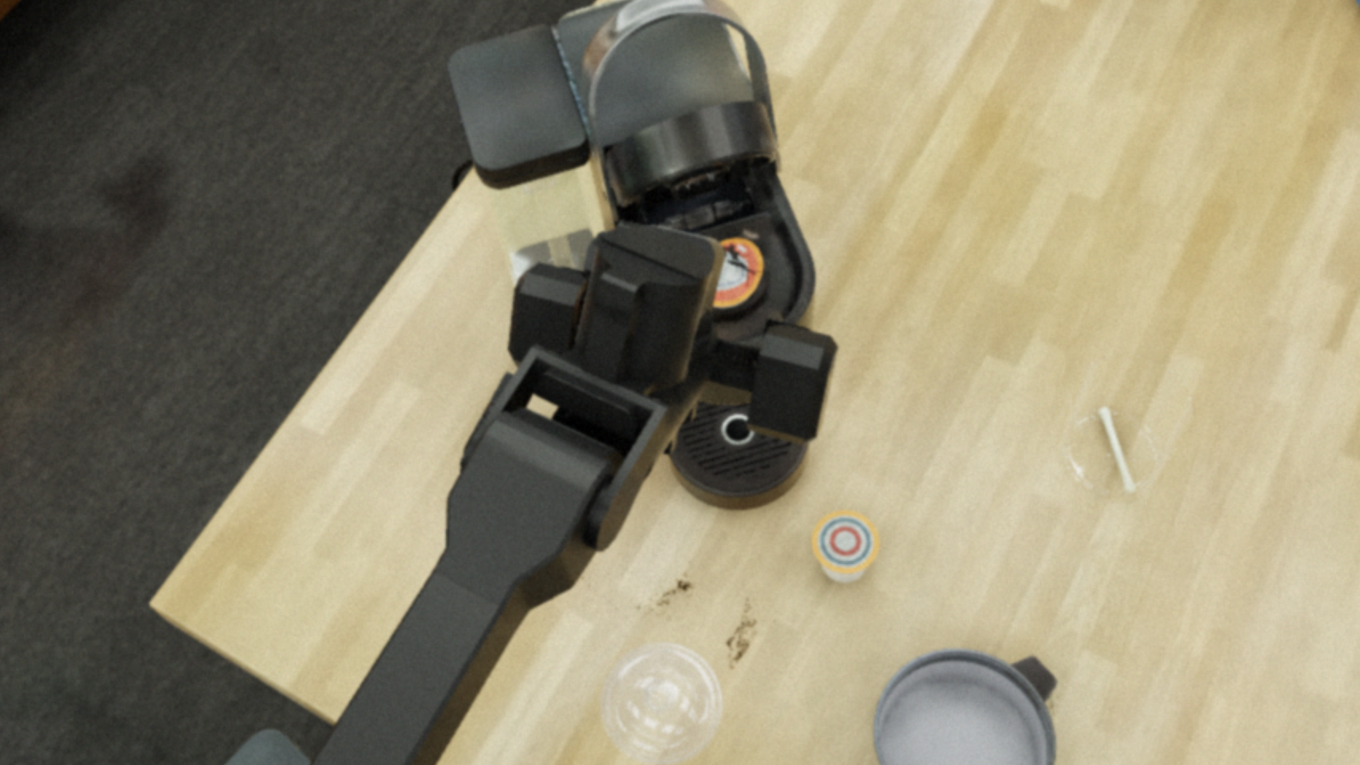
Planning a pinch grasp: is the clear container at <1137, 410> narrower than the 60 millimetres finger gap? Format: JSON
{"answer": false}
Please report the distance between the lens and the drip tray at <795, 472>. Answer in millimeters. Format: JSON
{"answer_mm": 1162}
